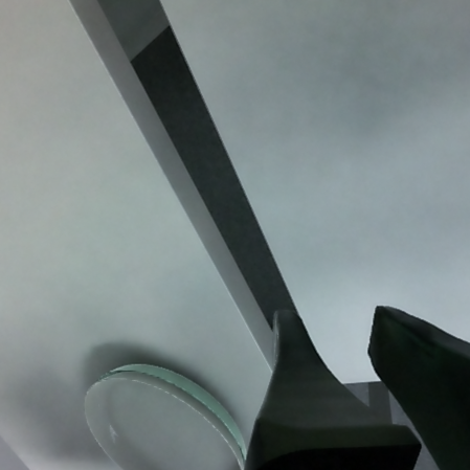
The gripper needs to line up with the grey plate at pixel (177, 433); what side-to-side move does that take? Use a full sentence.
The horizontal offset in the image from the tool tip to the grey plate at pixel (177, 433) is 8.0 cm to the left.
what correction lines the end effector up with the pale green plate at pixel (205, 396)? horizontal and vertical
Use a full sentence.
Aiming the tool tip at the pale green plate at pixel (205, 396) without moving forward requires 5.0 cm to the left and 14.6 cm down.
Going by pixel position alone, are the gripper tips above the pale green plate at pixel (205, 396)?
Yes.
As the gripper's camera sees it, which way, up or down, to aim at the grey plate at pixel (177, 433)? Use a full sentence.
Seen from the hand camera, aiming at the grey plate at pixel (177, 433) calls for a shift down.
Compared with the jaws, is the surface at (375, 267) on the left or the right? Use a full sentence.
To line up with the surface at (375, 267), the gripper must shift right.
